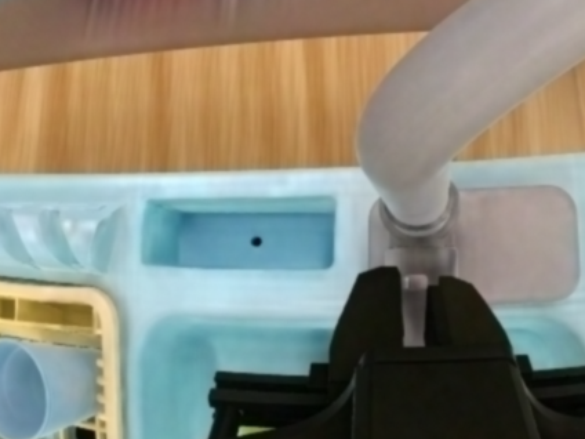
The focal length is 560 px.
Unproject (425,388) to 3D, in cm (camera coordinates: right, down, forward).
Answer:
(2.1, 2.8, 8.7)

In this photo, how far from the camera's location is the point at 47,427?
0.225m

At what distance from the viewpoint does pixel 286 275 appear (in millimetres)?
246

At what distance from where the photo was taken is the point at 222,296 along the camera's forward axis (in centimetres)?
25.3

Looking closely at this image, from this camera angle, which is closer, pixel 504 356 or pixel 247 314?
pixel 504 356

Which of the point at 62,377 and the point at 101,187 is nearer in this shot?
the point at 62,377

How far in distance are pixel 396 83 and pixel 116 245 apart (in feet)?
0.697

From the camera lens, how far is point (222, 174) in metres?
0.261

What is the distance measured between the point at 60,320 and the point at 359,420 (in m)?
0.272

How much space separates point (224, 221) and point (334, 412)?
204mm

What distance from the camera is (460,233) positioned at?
0.216m

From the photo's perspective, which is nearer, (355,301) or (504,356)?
(504,356)

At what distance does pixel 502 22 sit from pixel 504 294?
0.154m

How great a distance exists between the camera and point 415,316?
178 millimetres

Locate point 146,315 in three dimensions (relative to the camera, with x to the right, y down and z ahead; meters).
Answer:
(-0.070, 0.046, 0.262)

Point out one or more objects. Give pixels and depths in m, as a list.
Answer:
- gray toy faucet spout (540, 2): 0.074 m
- blue cup (10, 388): 0.256 m

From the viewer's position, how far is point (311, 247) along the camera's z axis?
0.284m

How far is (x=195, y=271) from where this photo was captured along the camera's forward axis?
258 millimetres
